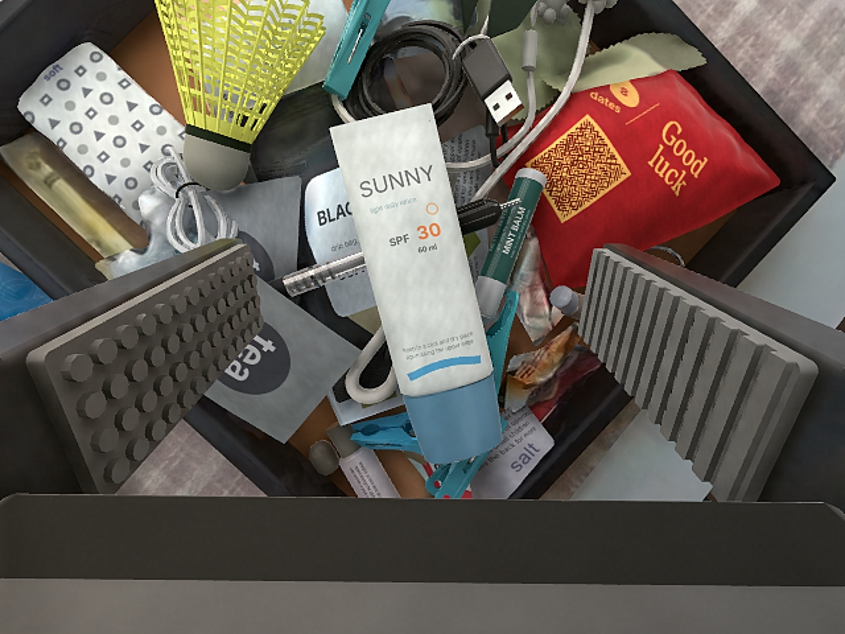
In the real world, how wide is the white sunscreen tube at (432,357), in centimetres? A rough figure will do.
4 centimetres
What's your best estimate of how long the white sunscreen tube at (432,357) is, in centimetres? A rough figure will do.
12 centimetres
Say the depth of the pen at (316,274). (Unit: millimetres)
172 millimetres
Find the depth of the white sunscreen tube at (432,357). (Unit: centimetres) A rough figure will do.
16 centimetres
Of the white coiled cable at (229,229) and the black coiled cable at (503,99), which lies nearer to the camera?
The black coiled cable
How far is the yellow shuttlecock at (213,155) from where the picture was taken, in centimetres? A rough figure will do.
16 centimetres
